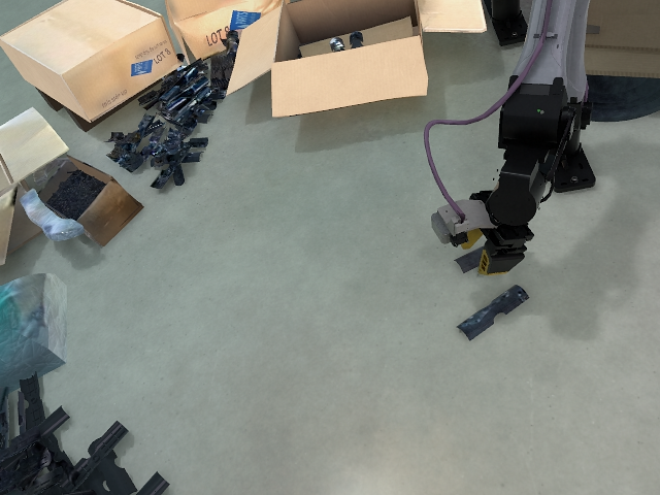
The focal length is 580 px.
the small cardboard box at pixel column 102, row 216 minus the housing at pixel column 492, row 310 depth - 0.3 m
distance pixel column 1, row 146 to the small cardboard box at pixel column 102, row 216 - 0.3 m
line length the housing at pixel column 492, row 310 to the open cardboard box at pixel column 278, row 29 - 0.8 m
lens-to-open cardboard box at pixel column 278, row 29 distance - 1.3 m
